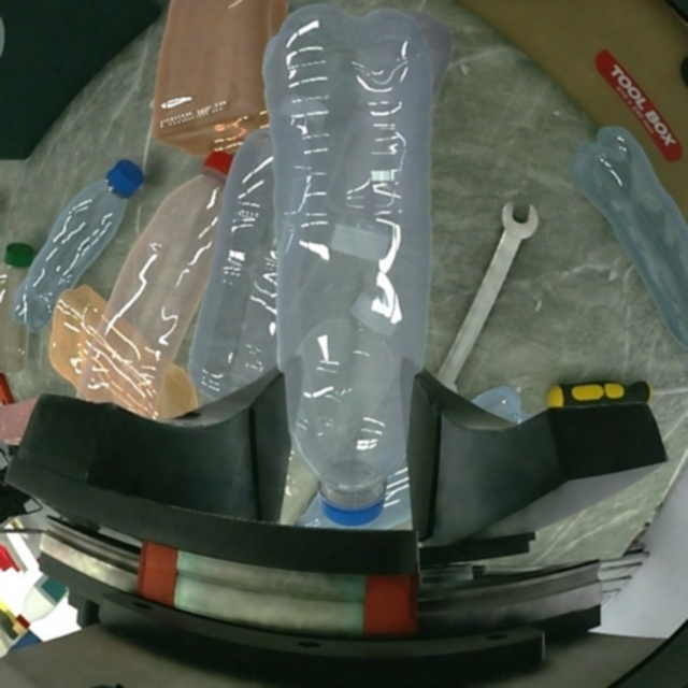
the silver wrench at column 454, row 357 depth - 24 centimeters
camera range to the spot at pixel column 607, row 115 - 15 centimeters
farther from viewpoint the spot at pixel column 521, row 604 vs the empty blue plastic bottle at column 73, row 226 - the empty blue plastic bottle at column 73, row 226
extra camera distance the spot at pixel column 497, row 304 compared to the pale blue plastic bottle at column 369, row 177 - 14 centimeters
the spot at pixel column 22, row 244 range from camera - 26 centimeters
camera range to the spot at pixel column 137, row 120 - 23 centimeters
the spot at pixel column 137, row 184 depth from viewpoint - 21 centimeters
